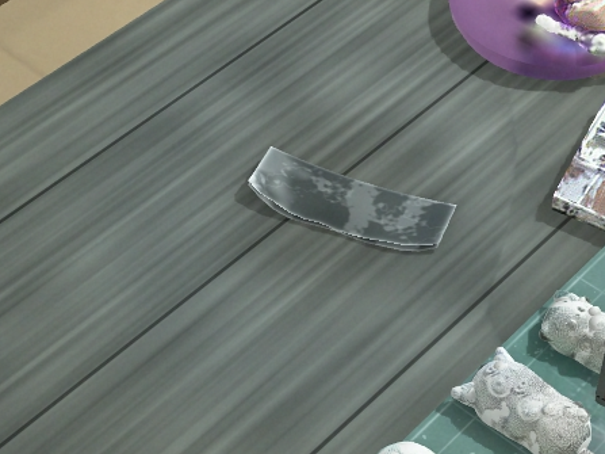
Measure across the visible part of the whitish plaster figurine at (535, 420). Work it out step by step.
Real size ≈ 4.1 cm
Endpoints: (519, 443), (556, 391)
Size in pixels = sqrt((556 - 519)^2 + (443 - 391)^2) = 64 px
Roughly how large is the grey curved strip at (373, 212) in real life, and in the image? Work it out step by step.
Real size ≈ 15.2 cm
Endpoints: (253, 174), (443, 234)
Size in pixels = sqrt((443 - 253)^2 + (234 - 174)^2) = 199 px
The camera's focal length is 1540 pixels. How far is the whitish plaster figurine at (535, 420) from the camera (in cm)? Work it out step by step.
Depth = focal length * real size / size in pixels = 1540 * 4.1 / 64 = 98.7 cm
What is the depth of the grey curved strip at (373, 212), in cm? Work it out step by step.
Depth = focal length * real size / size in pixels = 1540 * 15.2 / 199 = 117.6 cm
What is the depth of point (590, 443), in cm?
101.5
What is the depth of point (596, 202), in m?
1.154
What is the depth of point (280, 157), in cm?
118.5
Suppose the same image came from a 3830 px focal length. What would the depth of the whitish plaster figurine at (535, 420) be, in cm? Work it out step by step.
Depth = focal length * real size / size in pixels = 3830 * 4.1 / 64 = 245.4 cm
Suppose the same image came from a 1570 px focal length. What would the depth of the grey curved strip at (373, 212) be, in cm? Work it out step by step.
Depth = focal length * real size / size in pixels = 1570 * 15.2 / 199 = 119.9 cm
